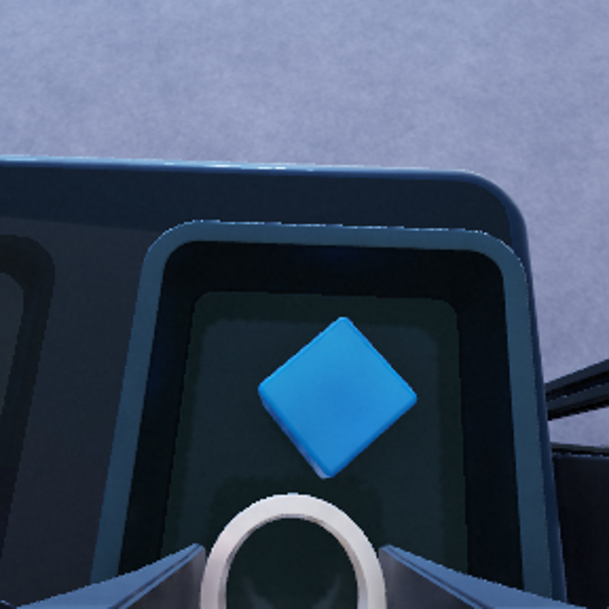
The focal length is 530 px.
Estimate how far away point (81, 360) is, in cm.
13.7
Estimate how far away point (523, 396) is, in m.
0.131
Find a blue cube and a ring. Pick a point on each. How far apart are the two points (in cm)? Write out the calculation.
Blue cube: pixel (303, 394), depth ≈ 13.4 cm
Ring: pixel (214, 565), depth ≈ 11.7 cm
Gap in the image plane ≈ 4.0 cm
Depth gap = 13.4 − 11.7 = 1.7 cm
Distance = √(gap in the image plane² + depth gap²) = √(4.0² + 1.7²) = 4.3 cm
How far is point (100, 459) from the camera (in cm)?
12.9
